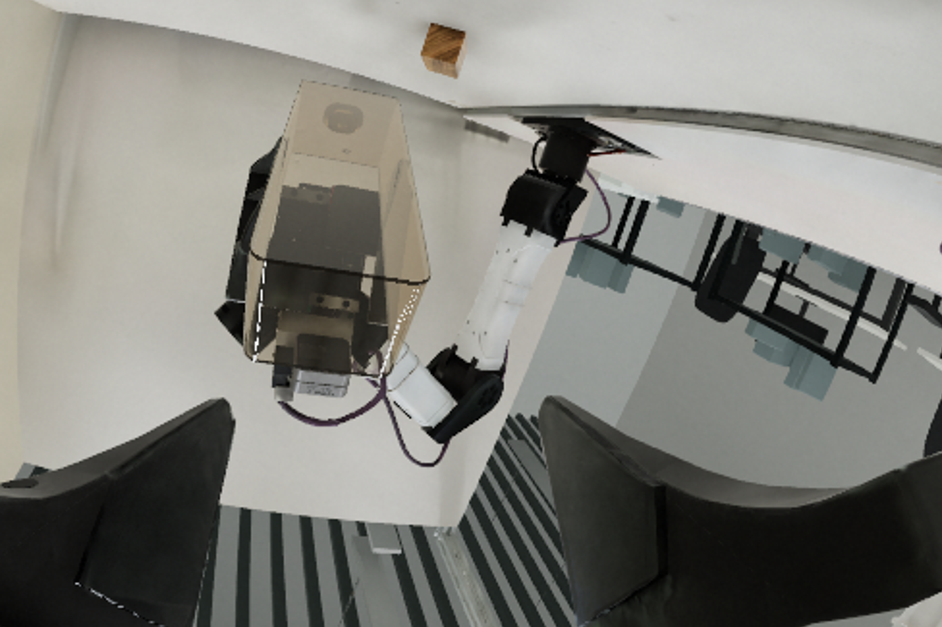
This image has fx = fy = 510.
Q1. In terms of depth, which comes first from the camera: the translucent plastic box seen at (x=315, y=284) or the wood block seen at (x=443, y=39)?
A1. The translucent plastic box.

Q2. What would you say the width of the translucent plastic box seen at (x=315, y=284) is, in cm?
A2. 7.4 cm.

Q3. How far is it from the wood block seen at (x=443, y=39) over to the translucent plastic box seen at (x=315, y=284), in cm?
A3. 26.7 cm.

